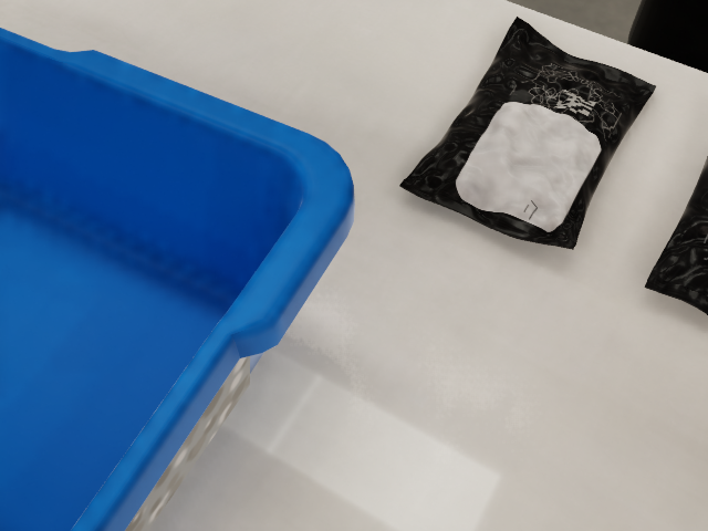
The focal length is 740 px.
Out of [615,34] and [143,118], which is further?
[615,34]

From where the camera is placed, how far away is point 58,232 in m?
0.321

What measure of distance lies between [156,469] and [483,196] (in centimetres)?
19.4

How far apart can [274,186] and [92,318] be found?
0.105 metres

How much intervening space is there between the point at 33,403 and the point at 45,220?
0.284 feet

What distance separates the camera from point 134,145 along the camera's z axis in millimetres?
270

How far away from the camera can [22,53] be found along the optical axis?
26.6 centimetres

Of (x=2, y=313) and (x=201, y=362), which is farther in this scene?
(x=2, y=313)

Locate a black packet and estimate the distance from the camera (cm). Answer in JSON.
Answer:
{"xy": [508, 180], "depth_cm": 32.4}

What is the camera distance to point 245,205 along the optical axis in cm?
26.3

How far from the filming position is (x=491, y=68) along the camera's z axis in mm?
372

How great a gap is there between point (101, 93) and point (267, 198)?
70 mm

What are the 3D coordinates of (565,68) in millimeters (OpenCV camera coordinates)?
(107, -99, 371)

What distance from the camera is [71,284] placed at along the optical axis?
0.307 metres

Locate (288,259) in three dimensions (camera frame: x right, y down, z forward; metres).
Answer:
(-0.019, -0.002, 0.214)

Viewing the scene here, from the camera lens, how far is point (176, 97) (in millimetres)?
250

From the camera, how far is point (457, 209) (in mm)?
327

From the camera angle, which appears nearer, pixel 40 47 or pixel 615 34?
pixel 40 47
